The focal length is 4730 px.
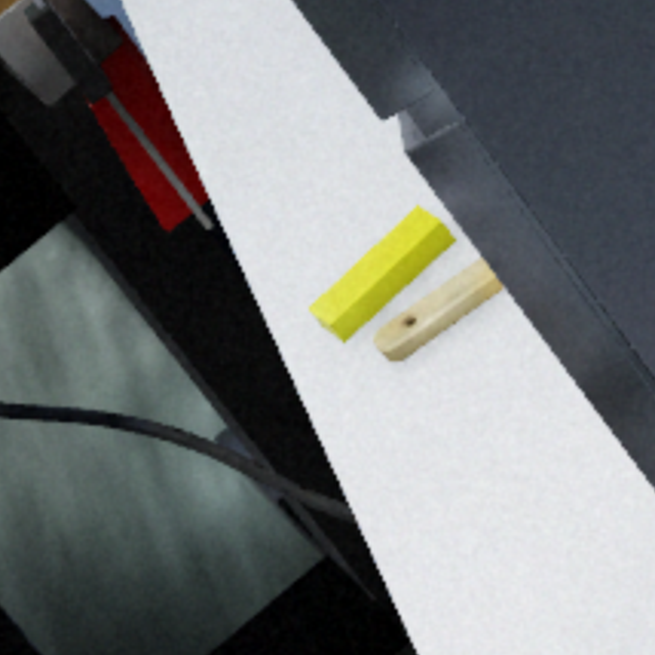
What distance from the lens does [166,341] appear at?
328.3cm

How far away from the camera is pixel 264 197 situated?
2.550 m

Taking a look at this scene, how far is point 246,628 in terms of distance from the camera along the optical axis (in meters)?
3.435

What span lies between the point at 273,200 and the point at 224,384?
0.714 metres

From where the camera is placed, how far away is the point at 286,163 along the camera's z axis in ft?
8.408

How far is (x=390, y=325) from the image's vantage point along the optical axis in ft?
7.770

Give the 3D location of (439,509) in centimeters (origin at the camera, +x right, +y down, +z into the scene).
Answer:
(5.3, 8.7, 225.0)

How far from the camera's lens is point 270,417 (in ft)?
10.728

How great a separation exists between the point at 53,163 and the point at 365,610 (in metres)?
0.441

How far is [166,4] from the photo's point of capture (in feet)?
9.092

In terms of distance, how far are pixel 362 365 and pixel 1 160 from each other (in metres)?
0.782

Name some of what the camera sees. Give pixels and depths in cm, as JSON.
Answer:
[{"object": "wooden spatula", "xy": [399, 332], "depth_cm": 236.0}]

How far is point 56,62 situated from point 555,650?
80.3 cm

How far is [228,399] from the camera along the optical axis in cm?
325.2

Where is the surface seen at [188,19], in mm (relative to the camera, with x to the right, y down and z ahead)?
(-81, -178, 2743)
